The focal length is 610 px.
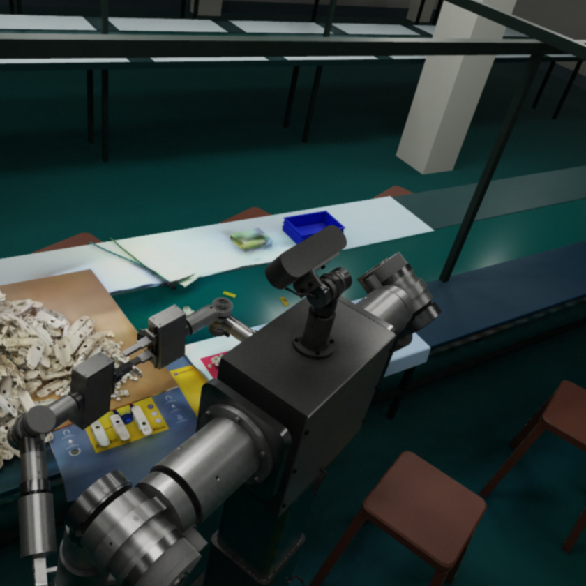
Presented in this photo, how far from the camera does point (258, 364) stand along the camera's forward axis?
94.1cm

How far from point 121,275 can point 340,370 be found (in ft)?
3.95

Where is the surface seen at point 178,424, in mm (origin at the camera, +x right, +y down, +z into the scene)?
(-290, 332, 1535)

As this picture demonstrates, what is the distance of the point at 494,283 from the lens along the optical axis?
2.36m

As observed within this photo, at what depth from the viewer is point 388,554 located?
220.0cm

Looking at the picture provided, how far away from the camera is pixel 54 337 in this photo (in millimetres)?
1674

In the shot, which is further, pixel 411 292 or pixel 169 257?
pixel 169 257

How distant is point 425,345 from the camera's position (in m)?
1.98

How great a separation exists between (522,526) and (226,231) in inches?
64.14

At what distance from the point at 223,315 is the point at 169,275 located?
0.47 meters

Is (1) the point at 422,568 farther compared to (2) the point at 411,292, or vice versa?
(1) the point at 422,568

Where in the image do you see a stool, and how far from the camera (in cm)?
(429, 508), 182.0 cm

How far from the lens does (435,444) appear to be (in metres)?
2.67

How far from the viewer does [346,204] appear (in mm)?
2660

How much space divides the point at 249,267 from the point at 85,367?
94.9 centimetres

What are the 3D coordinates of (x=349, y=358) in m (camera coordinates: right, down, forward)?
(0.092, 0.106, 0.993)

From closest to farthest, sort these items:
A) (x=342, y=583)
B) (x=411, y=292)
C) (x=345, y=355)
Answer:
(x=345, y=355), (x=411, y=292), (x=342, y=583)

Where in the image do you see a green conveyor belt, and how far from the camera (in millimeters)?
(481, 246), 2586 millimeters

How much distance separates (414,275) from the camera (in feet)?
4.32
